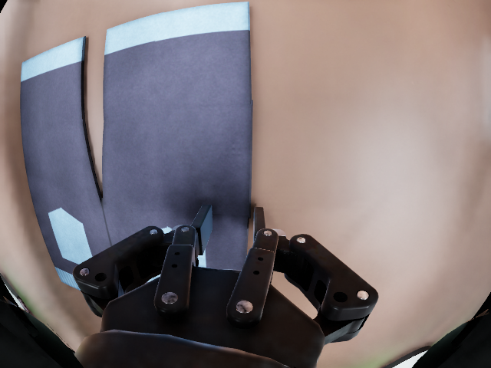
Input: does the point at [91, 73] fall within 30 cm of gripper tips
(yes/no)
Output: yes
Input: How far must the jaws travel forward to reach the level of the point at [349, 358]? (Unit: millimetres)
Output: 9 mm
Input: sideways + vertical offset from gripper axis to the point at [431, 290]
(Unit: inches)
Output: right by 10.5 in; down by 5.0 in
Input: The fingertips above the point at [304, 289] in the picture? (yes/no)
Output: yes
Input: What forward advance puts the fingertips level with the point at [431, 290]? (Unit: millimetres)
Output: 5 mm
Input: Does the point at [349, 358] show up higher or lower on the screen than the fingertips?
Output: lower
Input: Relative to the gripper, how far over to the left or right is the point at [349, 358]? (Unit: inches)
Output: right by 7.2 in
